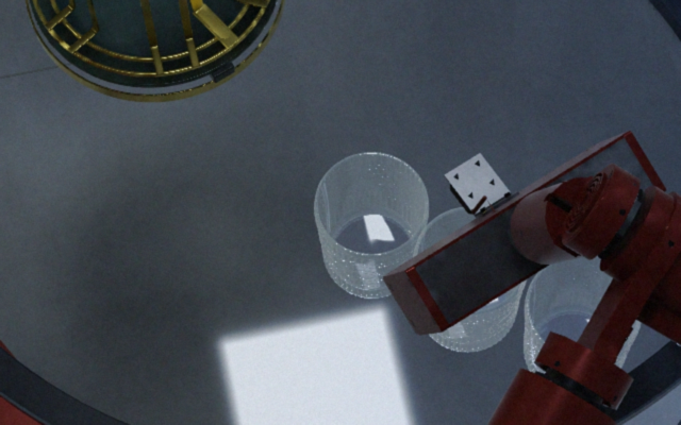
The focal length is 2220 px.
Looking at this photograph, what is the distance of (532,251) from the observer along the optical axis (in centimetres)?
126.5

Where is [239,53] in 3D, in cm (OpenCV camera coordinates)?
(-7.5, -11.8, 164.6)

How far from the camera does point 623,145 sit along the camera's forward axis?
132.7cm

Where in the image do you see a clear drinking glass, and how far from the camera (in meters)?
(354,232), 1.605 meters

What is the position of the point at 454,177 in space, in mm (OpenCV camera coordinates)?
(71, -22, 1381)

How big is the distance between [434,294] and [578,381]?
0.17m

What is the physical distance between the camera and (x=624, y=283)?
1175 millimetres

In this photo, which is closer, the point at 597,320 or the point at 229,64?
the point at 597,320

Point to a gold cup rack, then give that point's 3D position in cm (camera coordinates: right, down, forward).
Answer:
(103, 27), at (-17.8, -14.0, 166.8)

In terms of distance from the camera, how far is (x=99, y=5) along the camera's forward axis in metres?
1.68

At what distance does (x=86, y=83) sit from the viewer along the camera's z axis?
65.11 inches

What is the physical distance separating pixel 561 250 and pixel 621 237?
5.9cm

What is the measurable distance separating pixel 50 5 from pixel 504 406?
2.098 ft

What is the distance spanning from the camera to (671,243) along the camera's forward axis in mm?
1157

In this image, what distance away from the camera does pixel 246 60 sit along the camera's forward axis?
1.65m

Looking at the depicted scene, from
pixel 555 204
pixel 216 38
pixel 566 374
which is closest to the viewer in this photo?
pixel 566 374

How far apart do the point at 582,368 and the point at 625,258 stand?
6.2 centimetres

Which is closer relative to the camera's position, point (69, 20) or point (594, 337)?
point (594, 337)

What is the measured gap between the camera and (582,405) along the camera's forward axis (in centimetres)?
114.7
